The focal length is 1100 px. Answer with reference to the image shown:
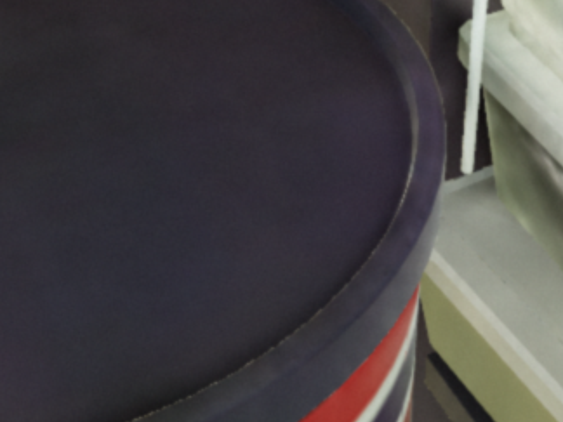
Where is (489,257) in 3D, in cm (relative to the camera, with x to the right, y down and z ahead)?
(9.7, 2.2, 51.4)

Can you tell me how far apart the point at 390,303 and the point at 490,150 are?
28.3 centimetres

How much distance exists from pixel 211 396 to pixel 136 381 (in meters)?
0.024

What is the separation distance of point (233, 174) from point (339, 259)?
4.6 centimetres

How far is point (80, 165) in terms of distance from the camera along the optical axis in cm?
32.5

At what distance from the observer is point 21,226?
12.07 inches

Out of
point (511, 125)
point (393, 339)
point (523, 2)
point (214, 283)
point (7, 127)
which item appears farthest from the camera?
point (511, 125)

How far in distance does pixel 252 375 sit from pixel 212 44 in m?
0.149

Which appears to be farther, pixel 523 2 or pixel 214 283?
pixel 523 2

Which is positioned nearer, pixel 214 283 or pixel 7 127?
pixel 214 283

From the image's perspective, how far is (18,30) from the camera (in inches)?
14.98

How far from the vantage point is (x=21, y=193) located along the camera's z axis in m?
0.317

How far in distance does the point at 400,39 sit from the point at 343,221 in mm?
79

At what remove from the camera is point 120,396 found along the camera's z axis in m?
0.261

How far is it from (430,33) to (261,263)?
0.739ft

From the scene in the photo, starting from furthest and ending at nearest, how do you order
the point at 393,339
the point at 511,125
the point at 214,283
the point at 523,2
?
the point at 511,125
the point at 523,2
the point at 393,339
the point at 214,283

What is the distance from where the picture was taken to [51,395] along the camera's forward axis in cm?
26.3

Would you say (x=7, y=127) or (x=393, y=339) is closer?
(x=393, y=339)

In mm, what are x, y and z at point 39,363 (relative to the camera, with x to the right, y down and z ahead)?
(-59, 37, 270)

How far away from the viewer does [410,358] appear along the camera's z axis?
0.354m

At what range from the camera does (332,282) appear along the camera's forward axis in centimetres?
28.5

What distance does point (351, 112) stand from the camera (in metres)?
0.338

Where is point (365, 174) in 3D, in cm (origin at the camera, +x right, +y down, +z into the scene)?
(2.4, -1.0, 31.6)
